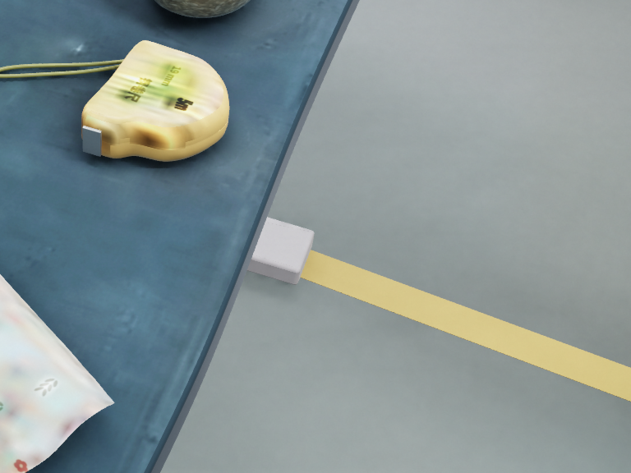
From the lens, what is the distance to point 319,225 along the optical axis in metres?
1.797

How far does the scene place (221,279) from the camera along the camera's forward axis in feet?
2.542

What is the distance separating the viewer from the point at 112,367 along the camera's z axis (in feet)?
2.396

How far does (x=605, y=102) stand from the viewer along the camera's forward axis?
2001mm

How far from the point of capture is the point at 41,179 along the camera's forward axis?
2.643 feet

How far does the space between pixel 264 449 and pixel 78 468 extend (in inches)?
35.39

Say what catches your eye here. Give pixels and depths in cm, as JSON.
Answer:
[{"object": "yellow tape measure", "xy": [158, 79], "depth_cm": 82.0}]

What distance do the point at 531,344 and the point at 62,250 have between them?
3.371 feet

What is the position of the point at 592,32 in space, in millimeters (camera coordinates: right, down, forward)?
(404, -297, 2093)

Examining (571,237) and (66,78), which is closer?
(66,78)

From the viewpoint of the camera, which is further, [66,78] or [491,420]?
[491,420]

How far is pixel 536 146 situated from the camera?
193.0cm

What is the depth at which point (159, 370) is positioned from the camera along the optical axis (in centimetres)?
73.3

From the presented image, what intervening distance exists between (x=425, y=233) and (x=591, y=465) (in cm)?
36.6

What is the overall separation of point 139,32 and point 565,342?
0.962 metres

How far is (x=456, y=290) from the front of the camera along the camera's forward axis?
1756 mm

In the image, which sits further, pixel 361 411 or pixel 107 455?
pixel 361 411

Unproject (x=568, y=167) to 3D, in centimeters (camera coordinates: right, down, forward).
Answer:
(33.7, -9.2, 191.2)
